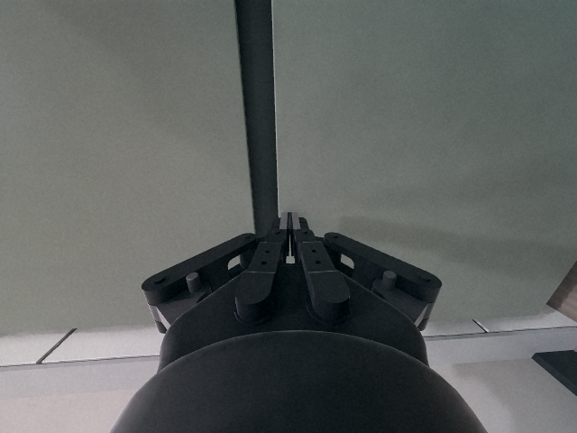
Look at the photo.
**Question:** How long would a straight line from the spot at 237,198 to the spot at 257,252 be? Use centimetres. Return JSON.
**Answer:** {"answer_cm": 12.1}

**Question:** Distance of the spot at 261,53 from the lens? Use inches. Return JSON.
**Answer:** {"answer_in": 6.1}

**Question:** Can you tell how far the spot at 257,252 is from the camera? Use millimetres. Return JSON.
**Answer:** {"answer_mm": 87}

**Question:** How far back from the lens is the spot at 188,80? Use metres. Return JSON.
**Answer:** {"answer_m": 0.155}

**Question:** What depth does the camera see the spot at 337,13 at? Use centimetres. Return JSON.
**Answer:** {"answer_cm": 12.6}

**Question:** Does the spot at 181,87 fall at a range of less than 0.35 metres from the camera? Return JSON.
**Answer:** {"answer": true}

